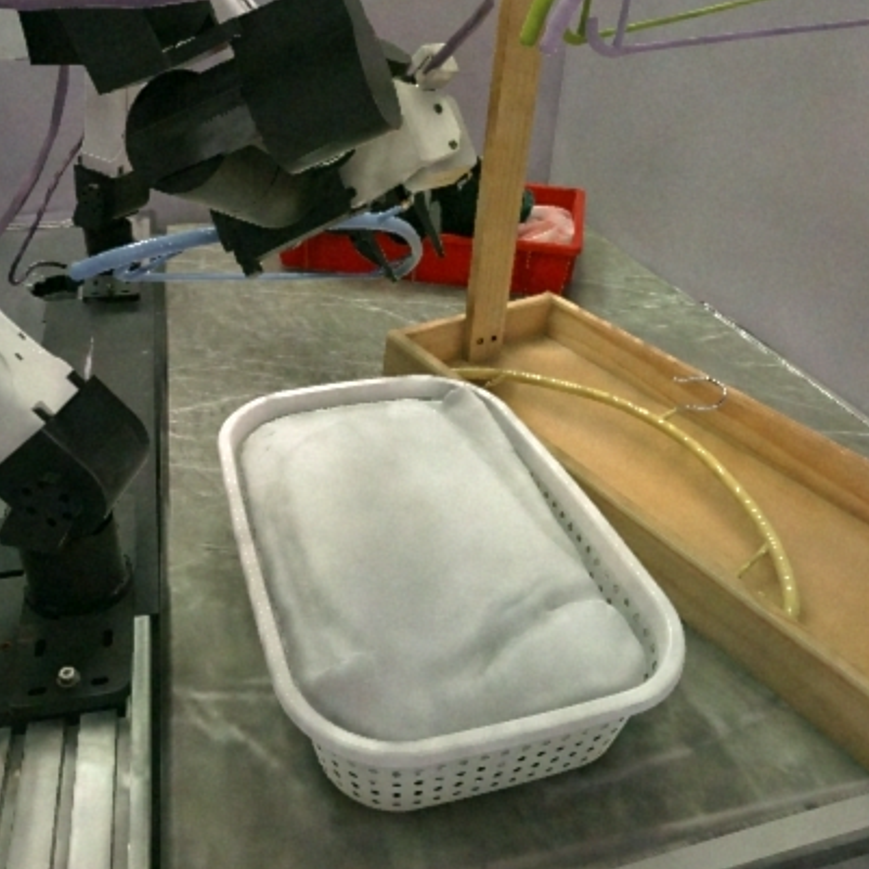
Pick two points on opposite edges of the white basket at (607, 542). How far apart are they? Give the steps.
True span ≈ 24.1 cm
Edge pixels: (255, 624), (617, 533)
Span in pixels = √((617 - 255)² + (624 - 533)²) = 373 px
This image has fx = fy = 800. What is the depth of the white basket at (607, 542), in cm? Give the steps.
Depth = focal length · true span / span in pixels = 800 · 24.1 / 373 = 51.7 cm
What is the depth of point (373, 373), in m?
0.889
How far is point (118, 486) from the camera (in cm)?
48.9
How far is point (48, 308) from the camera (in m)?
1.009
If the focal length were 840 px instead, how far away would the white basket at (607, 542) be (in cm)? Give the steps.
Depth = focal length · true span / span in pixels = 840 · 24.1 / 373 = 54.3 cm
